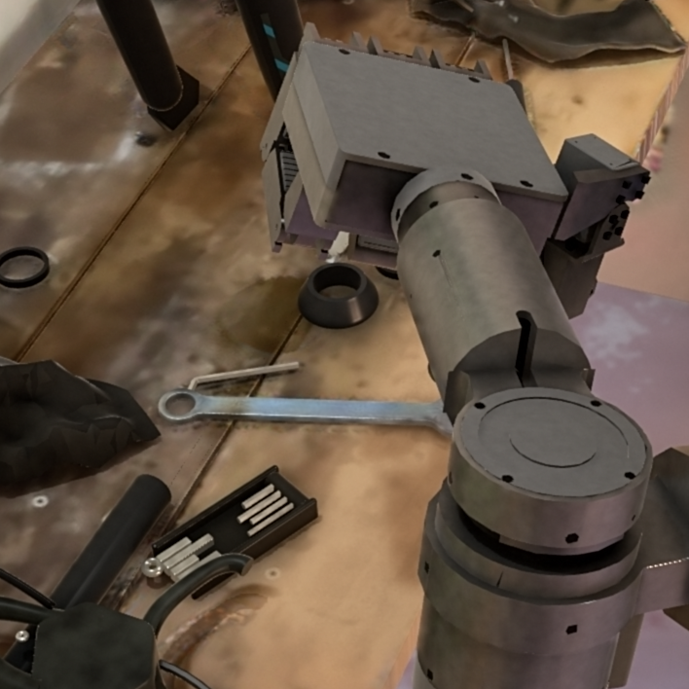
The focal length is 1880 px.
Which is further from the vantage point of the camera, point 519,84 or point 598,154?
point 519,84

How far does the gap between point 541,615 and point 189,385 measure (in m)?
0.52

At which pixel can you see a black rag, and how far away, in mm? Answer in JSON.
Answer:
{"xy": [24, 418], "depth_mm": 1026}

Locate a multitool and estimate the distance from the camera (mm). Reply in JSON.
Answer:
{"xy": [263, 528], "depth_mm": 987}

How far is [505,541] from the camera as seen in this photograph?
1.896ft

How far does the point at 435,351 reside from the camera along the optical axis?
637 millimetres

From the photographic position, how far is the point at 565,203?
2.421 feet

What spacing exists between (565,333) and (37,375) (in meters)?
0.48

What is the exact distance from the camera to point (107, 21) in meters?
1.16

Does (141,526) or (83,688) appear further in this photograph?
(141,526)

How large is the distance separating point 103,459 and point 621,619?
0.48m

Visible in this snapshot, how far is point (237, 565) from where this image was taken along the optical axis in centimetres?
93.8

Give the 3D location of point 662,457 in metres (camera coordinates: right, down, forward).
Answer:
(0.107, 0.038, 0.638)

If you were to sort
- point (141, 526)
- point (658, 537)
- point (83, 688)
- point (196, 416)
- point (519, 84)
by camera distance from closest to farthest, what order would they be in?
point (658, 537) → point (83, 688) → point (141, 526) → point (196, 416) → point (519, 84)

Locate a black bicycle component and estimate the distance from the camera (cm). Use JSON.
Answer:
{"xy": [59, 678], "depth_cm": 87.3}

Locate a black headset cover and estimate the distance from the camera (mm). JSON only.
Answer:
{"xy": [321, 312], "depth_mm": 1105}

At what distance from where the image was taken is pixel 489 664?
0.60m

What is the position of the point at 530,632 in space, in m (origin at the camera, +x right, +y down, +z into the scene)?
(0.058, 0.089, 0.585)

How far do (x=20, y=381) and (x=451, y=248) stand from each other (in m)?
0.43

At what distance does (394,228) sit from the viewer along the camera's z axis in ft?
2.36

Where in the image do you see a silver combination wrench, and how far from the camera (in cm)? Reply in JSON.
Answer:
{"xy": [224, 404], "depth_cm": 105.9}

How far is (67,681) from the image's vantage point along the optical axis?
0.87 meters
